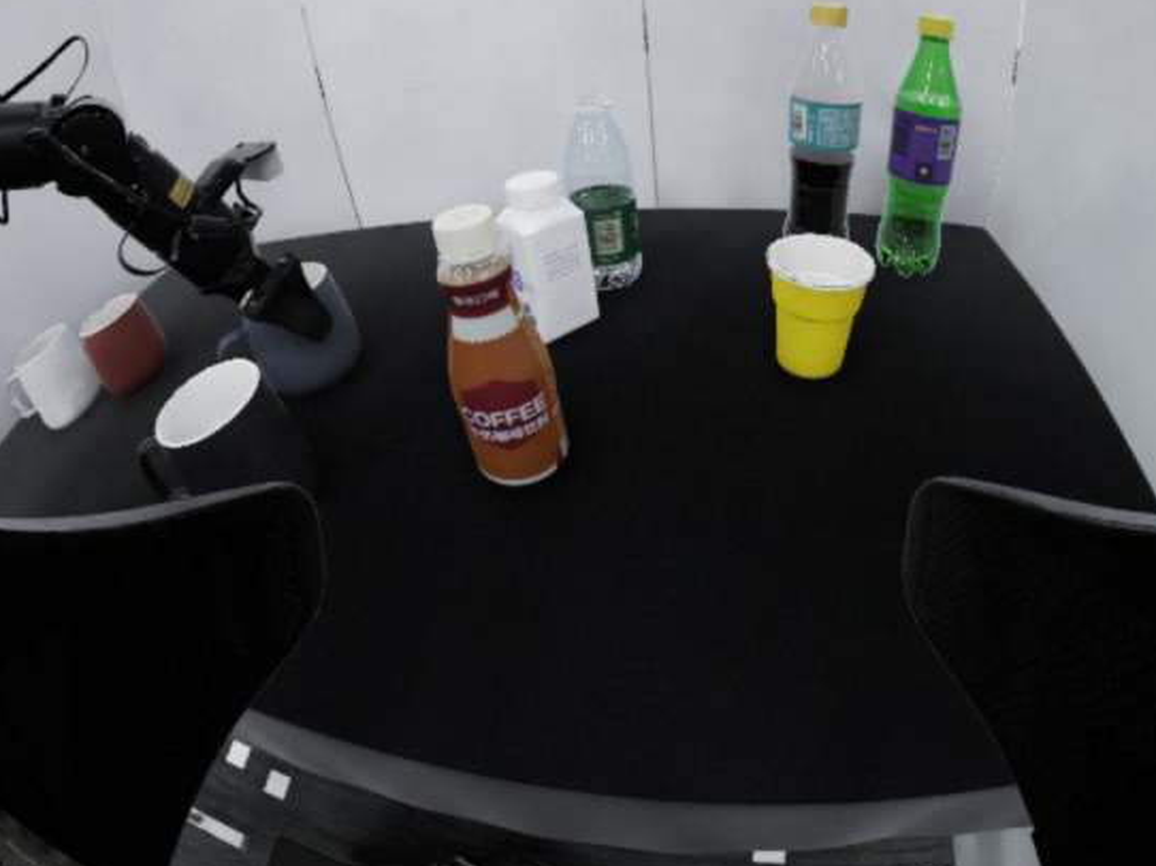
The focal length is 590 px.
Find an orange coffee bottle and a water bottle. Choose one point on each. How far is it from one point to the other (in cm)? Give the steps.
Orange coffee bottle: pixel (495, 333), depth ≈ 28.3 cm
Water bottle: pixel (596, 148), depth ≈ 43.1 cm
Offset across the image ≈ 17.4 cm
Depth offset = 43.1 − 28.3 = 14.8 cm
Distance = √(offset across the image² + depth offset²) = √(17.4² + 14.8²) = 22.8 cm
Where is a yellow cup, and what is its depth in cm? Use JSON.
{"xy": [817, 263], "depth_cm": 40.6}
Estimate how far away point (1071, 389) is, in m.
0.39
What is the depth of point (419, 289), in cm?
55.5
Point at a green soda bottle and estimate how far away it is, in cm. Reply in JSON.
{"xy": [935, 150], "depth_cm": 42.0}
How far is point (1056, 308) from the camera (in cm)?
46.7
